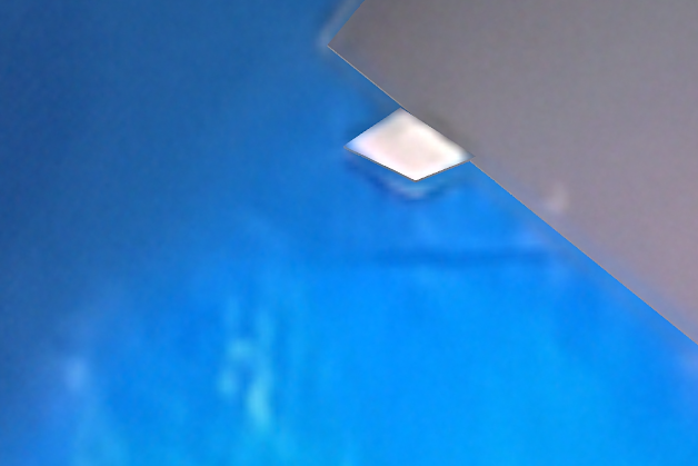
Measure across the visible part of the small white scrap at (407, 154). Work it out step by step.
Physical size ≈ 2.3 cm
Opposite edges: (398, 174), (424, 122)
Size in the image = √((424 − 398)² + (174 − 122)²) = 58 px
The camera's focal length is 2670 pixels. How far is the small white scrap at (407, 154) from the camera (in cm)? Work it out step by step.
Depth = focal length × physical size / size in the image = 2670 × 2.3 / 58 = 105.9 cm
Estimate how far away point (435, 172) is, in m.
1.012
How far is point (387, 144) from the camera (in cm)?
101.5
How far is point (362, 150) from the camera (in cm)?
101.4
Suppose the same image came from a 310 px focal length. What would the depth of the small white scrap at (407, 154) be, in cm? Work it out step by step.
Depth = focal length × physical size / size in the image = 310 × 2.3 / 58 = 12.3 cm
